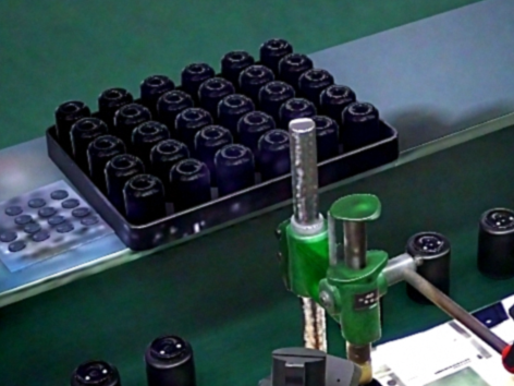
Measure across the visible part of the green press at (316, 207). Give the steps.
True size ≈ 26.2 cm
Endpoints: (291, 121), (358, 345)
Apparent size = √((358 - 291)² + (345 - 121)²) = 234 px
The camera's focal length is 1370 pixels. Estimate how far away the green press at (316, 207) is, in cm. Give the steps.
Distance from the camera = focal length · true size / apparent size = 1370 · 26.2 / 234 = 153.4 cm
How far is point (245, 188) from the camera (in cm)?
209.8
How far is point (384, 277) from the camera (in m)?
1.539
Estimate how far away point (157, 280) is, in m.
2.012
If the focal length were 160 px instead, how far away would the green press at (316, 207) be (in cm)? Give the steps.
Distance from the camera = focal length · true size / apparent size = 160 · 26.2 / 234 = 17.9 cm
